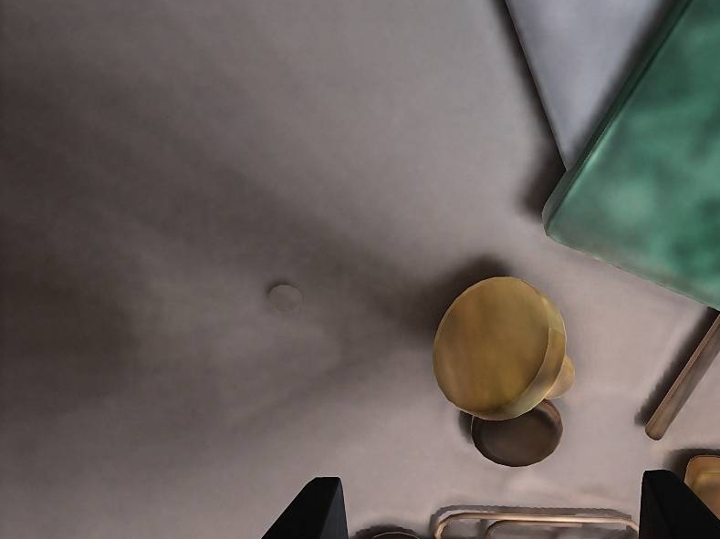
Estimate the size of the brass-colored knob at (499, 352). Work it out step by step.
Physical size ≈ 1.8 cm
Edge pixels: (483, 280), (514, 417)
Apparent size = √((514 − 483)² + (417 − 280)²) = 140 px
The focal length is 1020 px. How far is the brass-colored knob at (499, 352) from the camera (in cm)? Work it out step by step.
Depth = focal length × physical size ÷ apparent size = 1020 × 1.8 ÷ 140 = 13.1 cm
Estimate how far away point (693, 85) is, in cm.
11.3
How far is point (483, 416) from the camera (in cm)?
12.2
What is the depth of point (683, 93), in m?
0.113
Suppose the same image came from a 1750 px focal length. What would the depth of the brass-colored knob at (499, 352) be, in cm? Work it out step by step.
Depth = focal length × physical size ÷ apparent size = 1750 × 1.8 ÷ 140 = 22.5 cm
